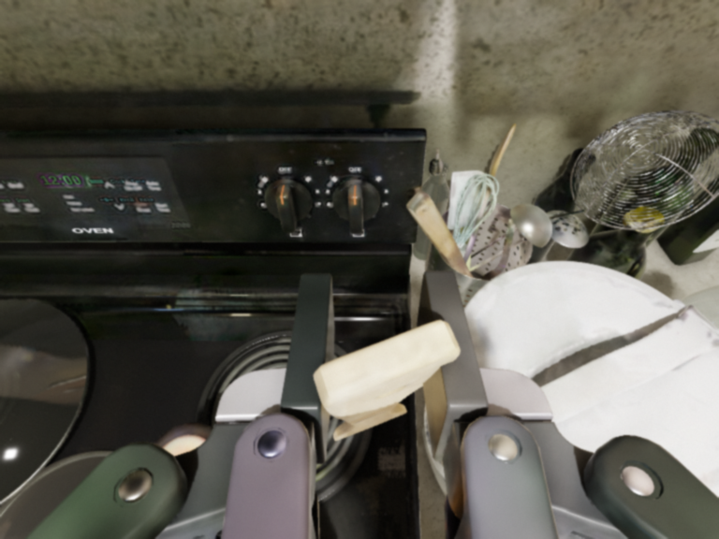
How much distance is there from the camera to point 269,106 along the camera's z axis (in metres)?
0.526

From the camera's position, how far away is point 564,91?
500 millimetres

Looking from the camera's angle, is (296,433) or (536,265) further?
(536,265)

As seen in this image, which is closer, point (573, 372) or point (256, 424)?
point (256, 424)

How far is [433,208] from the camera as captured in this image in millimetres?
483

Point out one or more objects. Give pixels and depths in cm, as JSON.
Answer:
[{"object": "pale green whisk", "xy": [462, 239], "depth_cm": 57.7}, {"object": "metal ladle", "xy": [539, 226], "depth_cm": 49.0}, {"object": "wooden spoon", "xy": [494, 164], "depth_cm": 52.0}, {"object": "round wire mesh utensil", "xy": [650, 114], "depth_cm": 47.1}, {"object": "wooden spatula", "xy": [398, 371], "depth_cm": 7.3}, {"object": "stove knob", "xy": [359, 202], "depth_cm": 44.0}]

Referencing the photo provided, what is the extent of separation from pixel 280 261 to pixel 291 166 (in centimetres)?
19.2

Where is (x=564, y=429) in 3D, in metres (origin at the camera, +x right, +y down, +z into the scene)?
(0.176, 0.138, 0.380)

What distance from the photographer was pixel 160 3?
16.70 inches

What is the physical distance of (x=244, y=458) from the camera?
67 mm

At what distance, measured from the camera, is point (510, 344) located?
1.340ft

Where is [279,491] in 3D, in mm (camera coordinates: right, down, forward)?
(-11, 32, 63)

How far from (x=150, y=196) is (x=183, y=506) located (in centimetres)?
48.3

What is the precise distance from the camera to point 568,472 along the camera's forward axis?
0.230 feet

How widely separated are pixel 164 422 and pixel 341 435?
1.353 ft

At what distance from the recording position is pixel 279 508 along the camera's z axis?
6.1 centimetres

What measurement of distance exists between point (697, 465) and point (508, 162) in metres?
0.394

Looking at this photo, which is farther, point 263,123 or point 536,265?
point 263,123
